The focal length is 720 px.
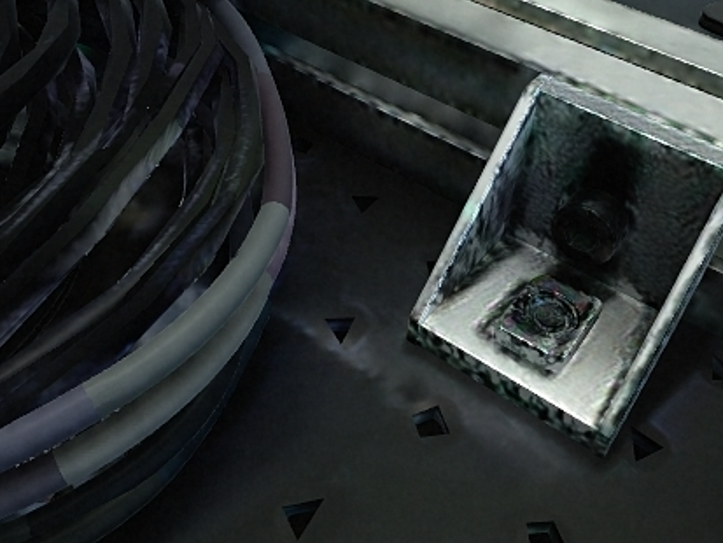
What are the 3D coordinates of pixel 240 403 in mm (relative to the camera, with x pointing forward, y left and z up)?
(124, 20, -22)

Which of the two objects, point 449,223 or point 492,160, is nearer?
point 492,160

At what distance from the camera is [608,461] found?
0.117 m

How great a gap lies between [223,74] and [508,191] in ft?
0.193

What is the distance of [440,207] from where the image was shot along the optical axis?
160mm

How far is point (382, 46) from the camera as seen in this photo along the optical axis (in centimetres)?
14.8

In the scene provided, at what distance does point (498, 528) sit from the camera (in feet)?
0.359

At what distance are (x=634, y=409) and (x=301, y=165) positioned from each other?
0.295 ft

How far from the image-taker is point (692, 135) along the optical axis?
0.114 meters

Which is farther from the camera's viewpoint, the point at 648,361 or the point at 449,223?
the point at 449,223

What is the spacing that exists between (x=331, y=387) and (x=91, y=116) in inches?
2.26

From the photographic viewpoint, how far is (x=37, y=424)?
85mm

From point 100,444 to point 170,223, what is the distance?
3.2 cm

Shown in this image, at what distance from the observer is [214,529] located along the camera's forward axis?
0.358 ft

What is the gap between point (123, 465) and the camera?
10.7 cm

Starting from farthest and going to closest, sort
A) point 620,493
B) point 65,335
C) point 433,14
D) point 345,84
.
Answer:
point 345,84 → point 433,14 → point 620,493 → point 65,335

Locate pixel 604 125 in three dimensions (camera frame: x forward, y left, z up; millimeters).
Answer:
(117, -41, 25)
